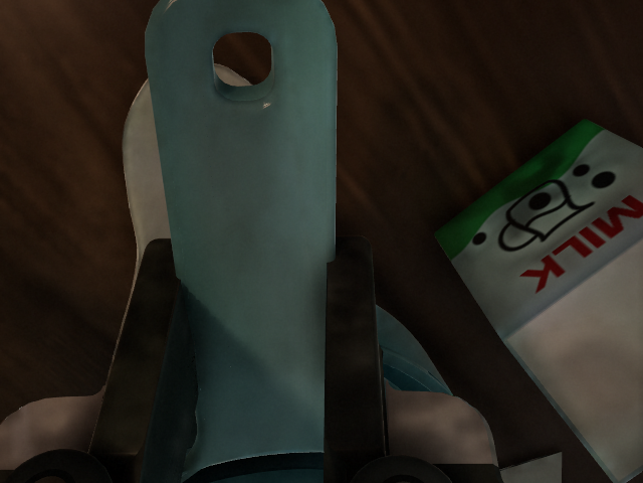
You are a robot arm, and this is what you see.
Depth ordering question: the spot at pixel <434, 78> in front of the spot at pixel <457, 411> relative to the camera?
no

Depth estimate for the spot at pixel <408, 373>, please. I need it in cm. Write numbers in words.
thirteen centimetres

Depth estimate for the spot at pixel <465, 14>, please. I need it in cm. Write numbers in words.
sixteen centimetres

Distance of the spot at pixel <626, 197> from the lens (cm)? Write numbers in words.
fourteen centimetres

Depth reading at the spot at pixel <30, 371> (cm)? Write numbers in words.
nineteen centimetres

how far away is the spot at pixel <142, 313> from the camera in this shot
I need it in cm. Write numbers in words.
eight centimetres

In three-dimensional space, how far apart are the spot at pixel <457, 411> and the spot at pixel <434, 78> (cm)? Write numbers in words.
eleven centimetres

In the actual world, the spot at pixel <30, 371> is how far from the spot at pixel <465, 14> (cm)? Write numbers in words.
fifteen centimetres

